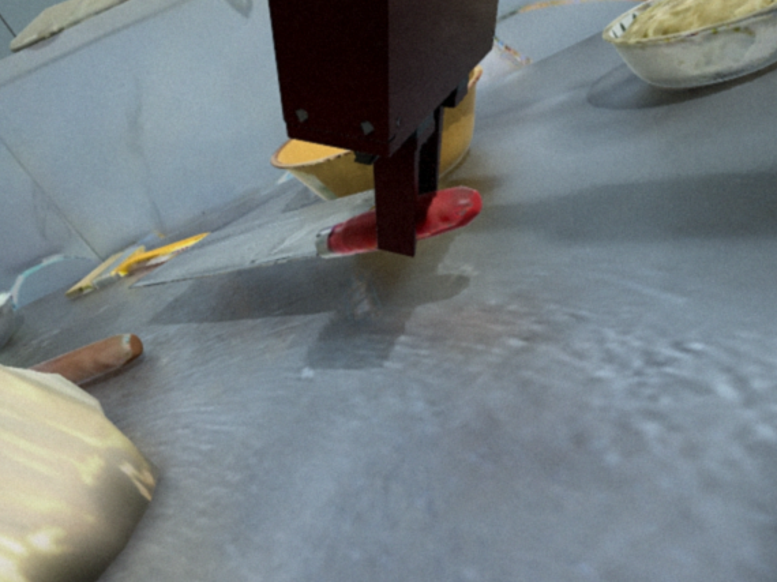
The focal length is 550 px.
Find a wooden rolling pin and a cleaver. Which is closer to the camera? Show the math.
Wooden rolling pin: at (105, 357), depth ≈ 41.5 cm
Cleaver: at (340, 225), depth ≈ 33.4 cm
Compare the depths: 33.4 < 41.5
Closer to the camera: cleaver
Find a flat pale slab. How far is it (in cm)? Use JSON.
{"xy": [79, 11], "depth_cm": 59.8}
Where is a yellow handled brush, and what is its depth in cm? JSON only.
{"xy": [122, 263], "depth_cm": 64.9}
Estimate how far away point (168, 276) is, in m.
0.437
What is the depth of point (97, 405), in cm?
34.0
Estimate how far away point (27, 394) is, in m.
0.274
